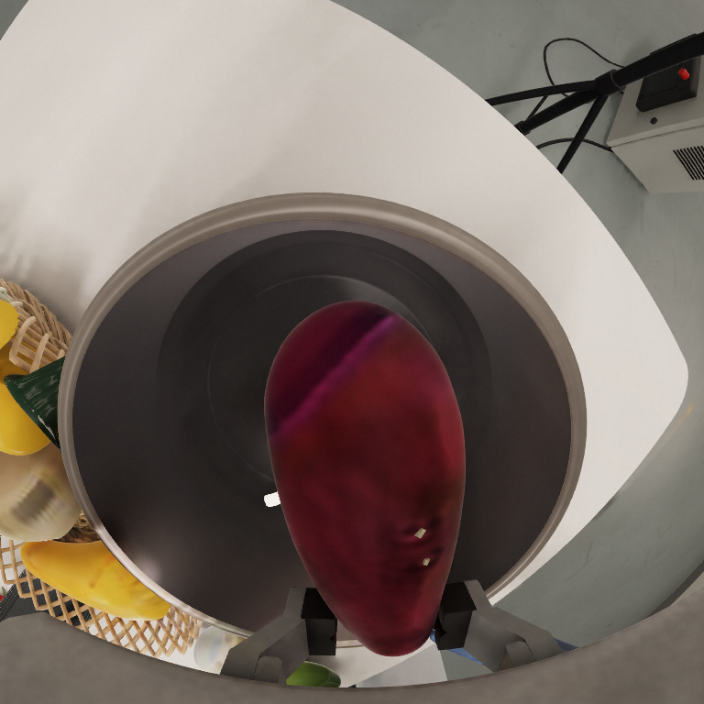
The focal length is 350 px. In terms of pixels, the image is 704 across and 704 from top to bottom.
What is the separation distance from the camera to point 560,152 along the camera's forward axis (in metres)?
0.809

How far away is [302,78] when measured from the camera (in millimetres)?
130

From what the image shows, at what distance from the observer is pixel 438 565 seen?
72 mm

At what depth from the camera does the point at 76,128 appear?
124 millimetres

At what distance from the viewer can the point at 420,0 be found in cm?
65.7

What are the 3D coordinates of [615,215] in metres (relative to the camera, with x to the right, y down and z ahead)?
(0.855, -0.442, 0.867)

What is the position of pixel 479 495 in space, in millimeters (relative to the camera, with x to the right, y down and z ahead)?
(58, 65, 144)

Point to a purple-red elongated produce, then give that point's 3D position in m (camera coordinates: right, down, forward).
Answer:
[393,549], at (0.009, 0.042, 0.066)

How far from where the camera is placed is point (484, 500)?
0.139 metres

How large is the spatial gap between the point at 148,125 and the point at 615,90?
0.573 m

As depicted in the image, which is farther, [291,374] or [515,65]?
[515,65]

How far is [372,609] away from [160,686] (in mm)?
53

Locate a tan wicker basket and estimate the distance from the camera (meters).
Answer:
[190, 636], 0.149 meters

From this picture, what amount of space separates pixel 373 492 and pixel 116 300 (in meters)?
0.071

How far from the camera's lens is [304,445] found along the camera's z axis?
66 mm

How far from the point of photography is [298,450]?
67 mm

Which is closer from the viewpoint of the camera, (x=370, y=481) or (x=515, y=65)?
(x=370, y=481)

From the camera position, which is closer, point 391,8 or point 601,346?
point 601,346

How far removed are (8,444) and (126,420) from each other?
7.1 centimetres
